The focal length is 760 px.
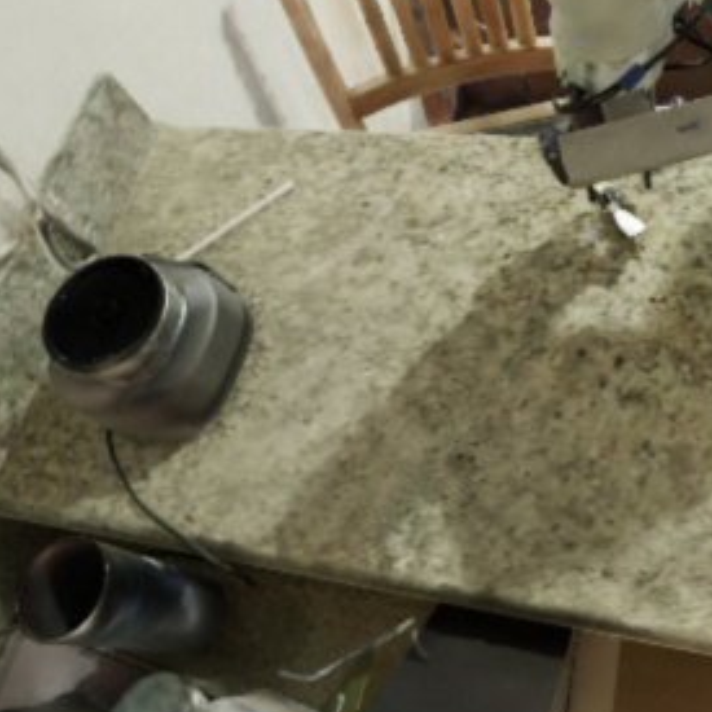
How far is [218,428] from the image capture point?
0.82 m

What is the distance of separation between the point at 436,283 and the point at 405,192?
129mm

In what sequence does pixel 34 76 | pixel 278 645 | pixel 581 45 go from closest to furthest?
pixel 581 45 < pixel 278 645 < pixel 34 76

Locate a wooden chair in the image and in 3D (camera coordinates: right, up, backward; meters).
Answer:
(495,58), at (0.234, 0.502, -1.223)

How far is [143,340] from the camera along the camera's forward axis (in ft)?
2.46

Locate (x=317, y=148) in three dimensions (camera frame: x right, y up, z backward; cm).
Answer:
(-4.4, 25.6, -93.5)

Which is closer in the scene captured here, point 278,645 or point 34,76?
point 278,645

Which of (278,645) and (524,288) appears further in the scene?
(278,645)

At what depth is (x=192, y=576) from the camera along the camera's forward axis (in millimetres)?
825

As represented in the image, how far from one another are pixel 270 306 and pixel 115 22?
1.388 feet

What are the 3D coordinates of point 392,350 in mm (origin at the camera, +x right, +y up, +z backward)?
(40, 8, -788)

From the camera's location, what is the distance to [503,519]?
681mm

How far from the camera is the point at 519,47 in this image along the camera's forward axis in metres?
1.20

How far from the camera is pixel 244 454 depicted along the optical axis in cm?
80.0

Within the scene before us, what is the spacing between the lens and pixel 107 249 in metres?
0.98

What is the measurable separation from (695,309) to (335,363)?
365 millimetres

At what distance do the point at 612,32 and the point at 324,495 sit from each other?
482 mm

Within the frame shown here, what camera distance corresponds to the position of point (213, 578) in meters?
0.88
